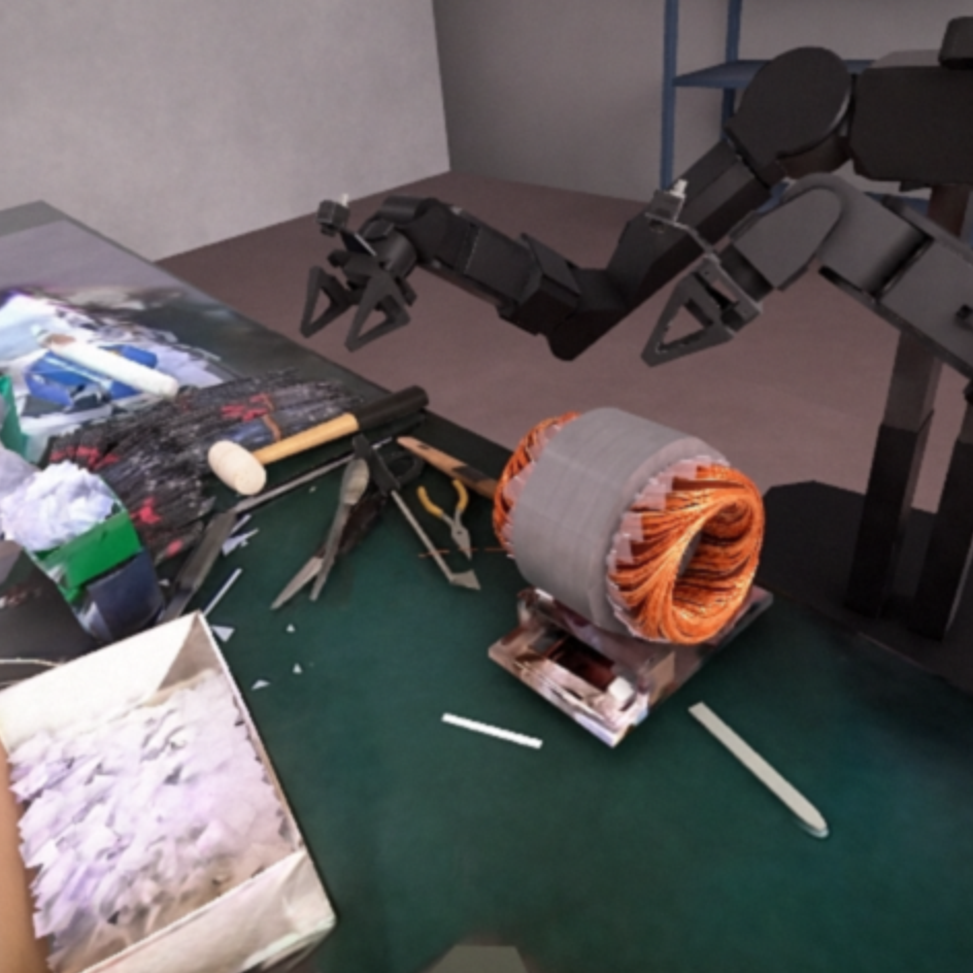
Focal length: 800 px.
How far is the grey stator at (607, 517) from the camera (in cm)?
55.3
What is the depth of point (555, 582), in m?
0.55
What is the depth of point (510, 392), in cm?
267.2
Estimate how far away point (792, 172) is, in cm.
97.7
